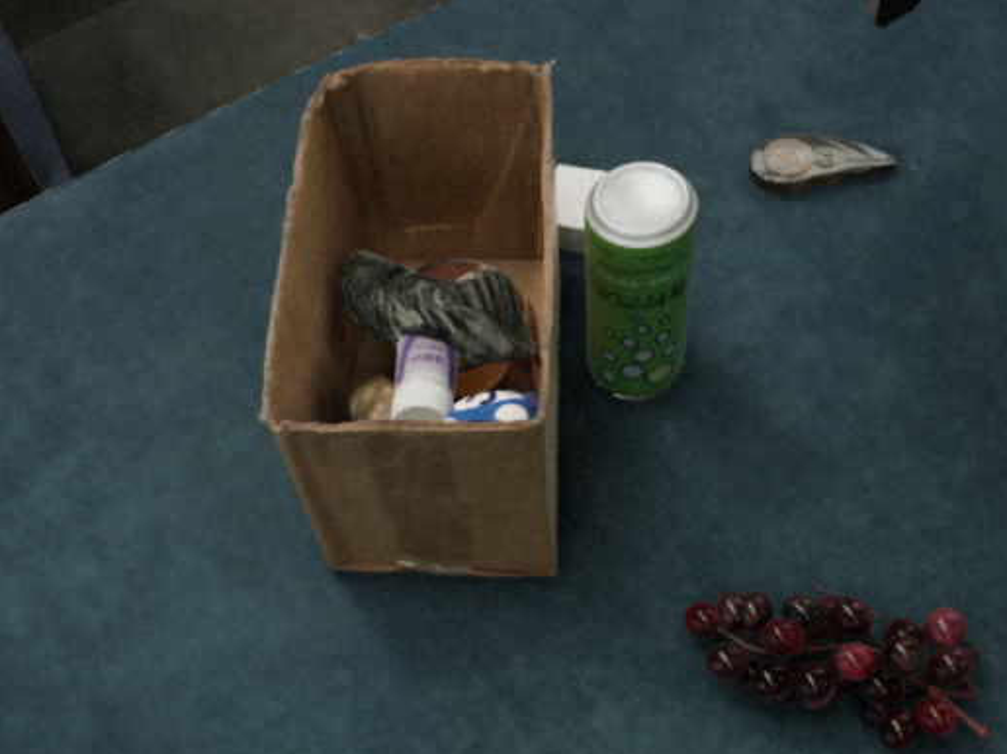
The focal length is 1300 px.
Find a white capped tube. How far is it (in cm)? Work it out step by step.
Location: (413, 360)
Edges: (397, 363), (457, 369)
Apparent span = √((457 − 397)² + (369 − 363)²) = 60 px
Actual span ≈ 3.2 cm
Depth = focal length × actual span ÷ apparent span = 1300 × 3.2 ÷ 60 = 69.3 cm
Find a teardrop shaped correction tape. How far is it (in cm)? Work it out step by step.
Location: (771, 170)
Edges: (748, 163), (897, 163)
Apparent span = 897 − 748 = 149 px
Actual span ≈ 9.1 cm
Depth = focal length × actual span ÷ apparent span = 1300 × 9.1 ÷ 149 = 79.4 cm
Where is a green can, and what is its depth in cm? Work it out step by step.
Location: (638, 303)
Edges: (587, 282), (692, 282)
Apparent span = 692 − 587 = 105 px
Actual span ≈ 5.6 cm
Depth = focal length × actual span ÷ apparent span = 1300 × 5.6 ÷ 105 = 69.3 cm
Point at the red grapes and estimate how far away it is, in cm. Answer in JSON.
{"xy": [777, 678], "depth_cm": 64.4}
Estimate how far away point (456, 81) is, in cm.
71.6
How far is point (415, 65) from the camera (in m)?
0.71
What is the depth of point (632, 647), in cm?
70.1
